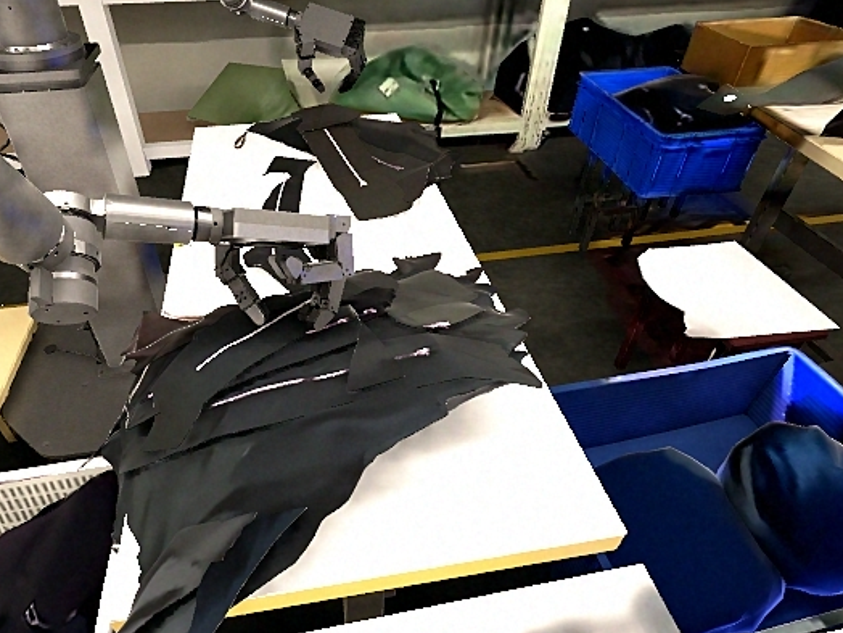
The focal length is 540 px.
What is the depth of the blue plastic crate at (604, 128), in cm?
179.4
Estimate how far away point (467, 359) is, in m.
0.675
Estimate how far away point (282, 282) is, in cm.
94.1
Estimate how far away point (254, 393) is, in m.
0.668
